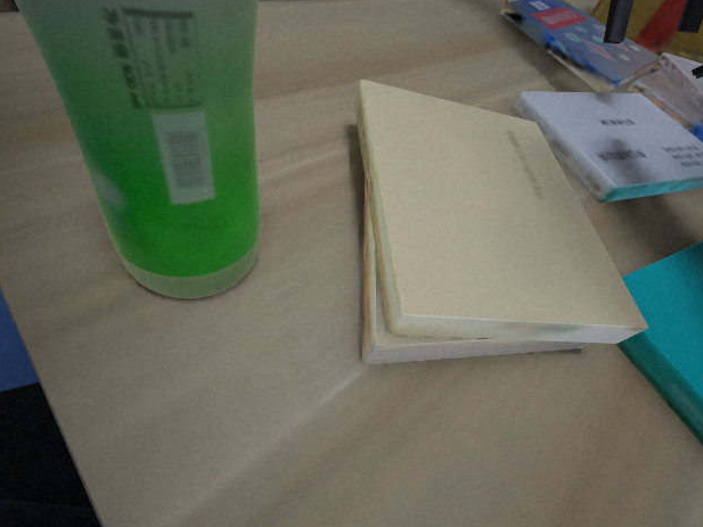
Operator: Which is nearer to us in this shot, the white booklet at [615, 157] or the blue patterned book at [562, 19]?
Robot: The white booklet is the nearer one.
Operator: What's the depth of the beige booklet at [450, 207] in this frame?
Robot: It's 19.2 cm away.
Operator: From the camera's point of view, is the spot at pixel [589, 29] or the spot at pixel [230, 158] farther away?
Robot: Farther: the spot at pixel [589, 29]
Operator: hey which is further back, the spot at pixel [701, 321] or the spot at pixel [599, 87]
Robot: The spot at pixel [599, 87] is further.
